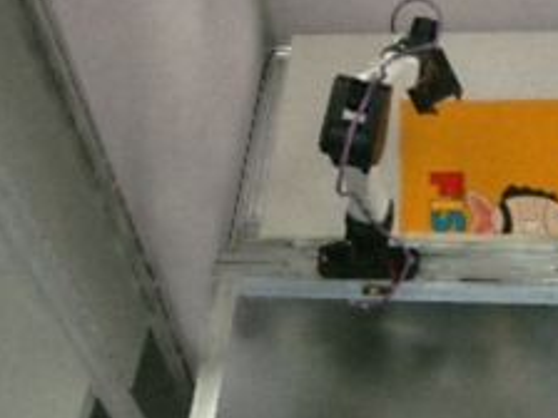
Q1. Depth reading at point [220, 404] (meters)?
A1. About 1.29 m.

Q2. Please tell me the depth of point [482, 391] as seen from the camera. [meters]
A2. About 1.25 m.

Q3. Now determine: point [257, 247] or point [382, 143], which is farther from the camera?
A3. Point [257, 247].

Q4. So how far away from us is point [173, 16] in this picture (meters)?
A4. About 1.22 m.

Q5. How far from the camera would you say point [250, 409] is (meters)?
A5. About 1.28 m.

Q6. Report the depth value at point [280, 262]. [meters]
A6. About 1.50 m.

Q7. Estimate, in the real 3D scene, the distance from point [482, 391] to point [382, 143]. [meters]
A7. About 0.47 m.

